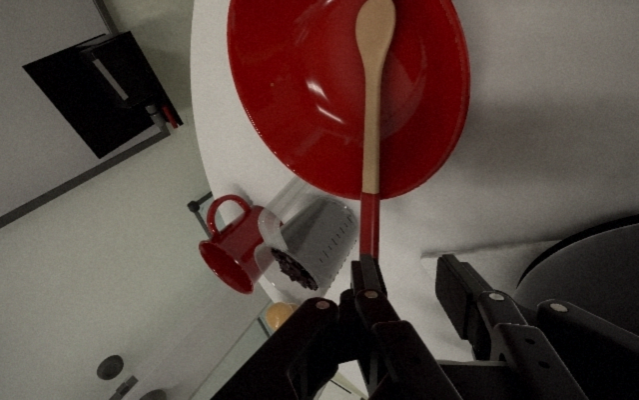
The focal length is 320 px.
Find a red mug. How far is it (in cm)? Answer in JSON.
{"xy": [223, 248], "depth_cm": 36.4}
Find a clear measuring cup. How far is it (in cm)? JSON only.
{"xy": [319, 220], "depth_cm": 30.3}
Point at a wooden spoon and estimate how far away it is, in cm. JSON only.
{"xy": [380, 12], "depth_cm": 18.7}
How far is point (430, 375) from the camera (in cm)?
7.6
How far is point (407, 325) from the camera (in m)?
0.095
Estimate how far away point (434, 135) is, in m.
0.192
